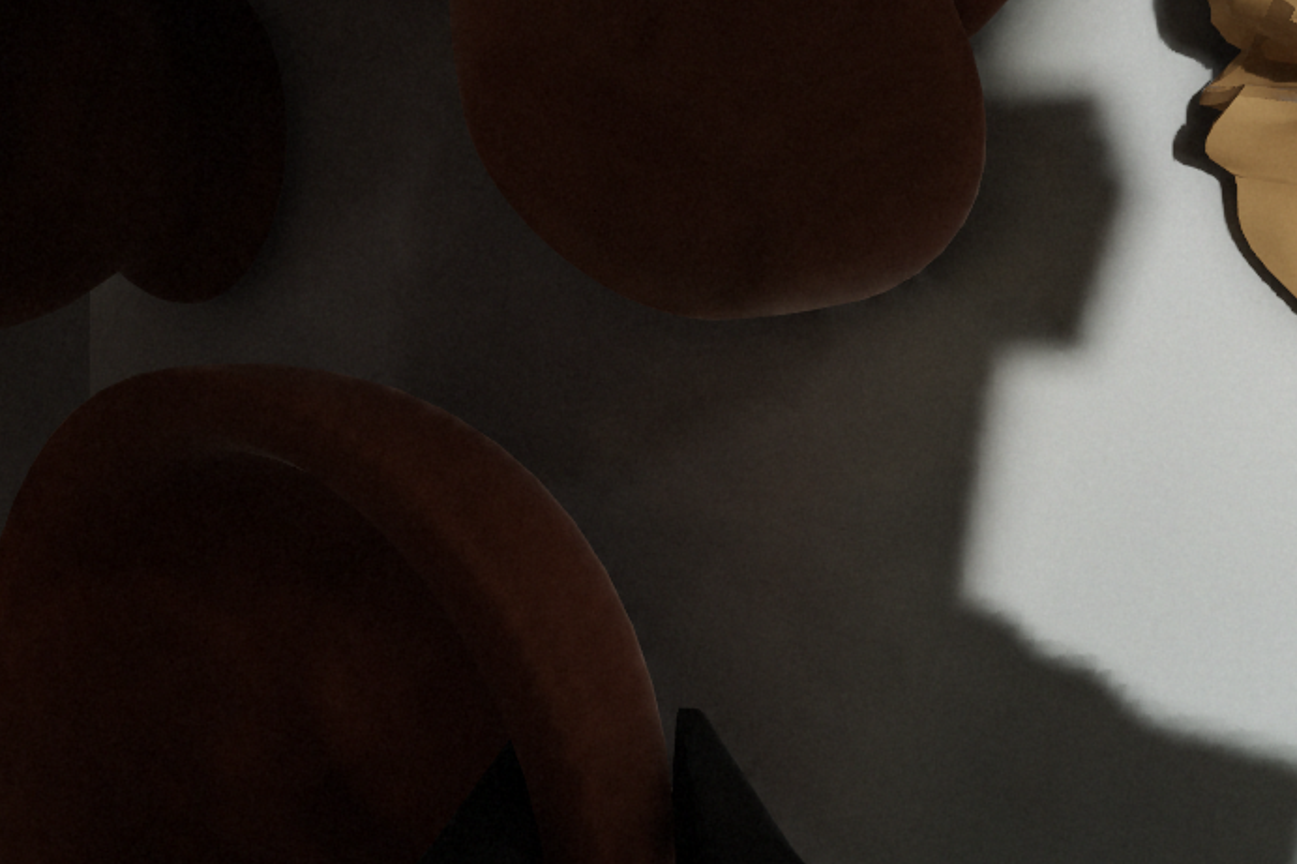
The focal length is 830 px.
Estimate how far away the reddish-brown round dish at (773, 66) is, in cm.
8.0
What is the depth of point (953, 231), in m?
0.087
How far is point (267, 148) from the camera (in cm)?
17.5
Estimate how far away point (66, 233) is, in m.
0.146
